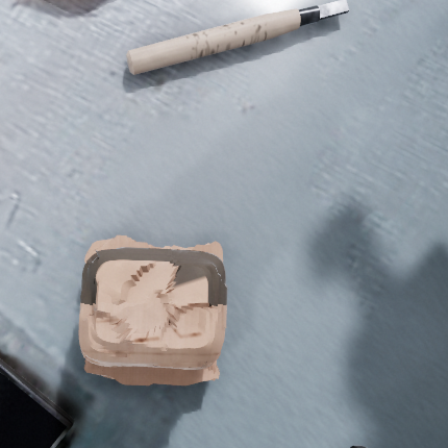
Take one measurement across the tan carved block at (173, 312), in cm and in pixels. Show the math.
Physical size ~ 5.4 cm
Edges: (80, 307), (225, 315)
Size in pixels = sqrt((225 - 80)**2 + (315 - 307)**2) = 145 px
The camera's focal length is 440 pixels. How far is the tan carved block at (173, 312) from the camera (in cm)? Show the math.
Distance = focal length * physical size / size in pixels = 440 * 5.4 / 145 = 16.4 cm
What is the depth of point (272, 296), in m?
0.244
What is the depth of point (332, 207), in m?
0.249
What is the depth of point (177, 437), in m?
0.237
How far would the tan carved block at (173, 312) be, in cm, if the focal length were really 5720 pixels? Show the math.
Distance = focal length * physical size / size in pixels = 5720 * 5.4 / 145 = 213.0 cm
